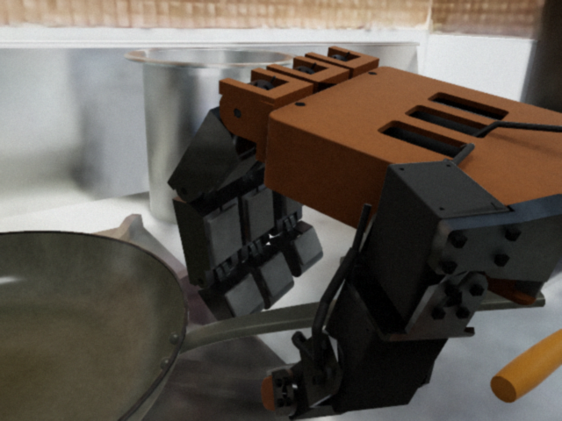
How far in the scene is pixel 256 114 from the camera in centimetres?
21.4

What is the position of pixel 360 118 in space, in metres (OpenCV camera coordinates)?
(0.035, -0.041, 0.207)

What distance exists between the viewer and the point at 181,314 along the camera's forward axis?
0.313m

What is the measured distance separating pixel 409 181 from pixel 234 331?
0.546 ft

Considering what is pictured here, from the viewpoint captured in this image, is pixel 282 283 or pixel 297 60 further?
pixel 282 283

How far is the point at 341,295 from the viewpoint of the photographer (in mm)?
171

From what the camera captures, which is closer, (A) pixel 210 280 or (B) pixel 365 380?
(B) pixel 365 380

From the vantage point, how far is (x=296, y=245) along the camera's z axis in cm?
34.4

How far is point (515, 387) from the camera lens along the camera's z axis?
12.98 inches

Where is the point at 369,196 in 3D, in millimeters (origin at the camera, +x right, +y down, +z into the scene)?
(35, -6, 187)

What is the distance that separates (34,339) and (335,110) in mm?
278

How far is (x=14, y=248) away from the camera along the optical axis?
403mm

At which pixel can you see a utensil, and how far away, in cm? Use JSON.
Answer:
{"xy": [521, 381], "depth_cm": 33.3}

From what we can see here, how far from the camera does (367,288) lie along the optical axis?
0.164 metres

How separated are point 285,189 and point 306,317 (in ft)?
0.297

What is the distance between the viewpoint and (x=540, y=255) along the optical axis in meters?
0.142

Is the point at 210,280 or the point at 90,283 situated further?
the point at 90,283

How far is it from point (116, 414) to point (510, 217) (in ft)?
0.812
